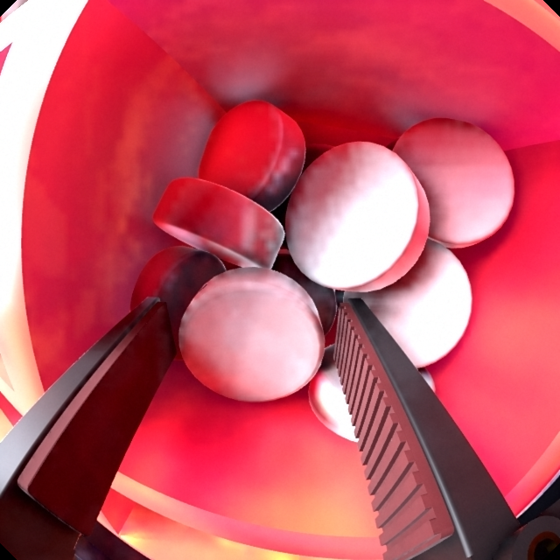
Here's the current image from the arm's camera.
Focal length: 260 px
Within 2 cm, is the end effector aimed at the surface at (311, 178)?
No.

Please estimate the fingertips' distance from the surface at (311, 130).
9.7 cm.

If we only count the gripper's forward direction, how far is the surface at (338, 83) from the fingertips?
1.1 cm.

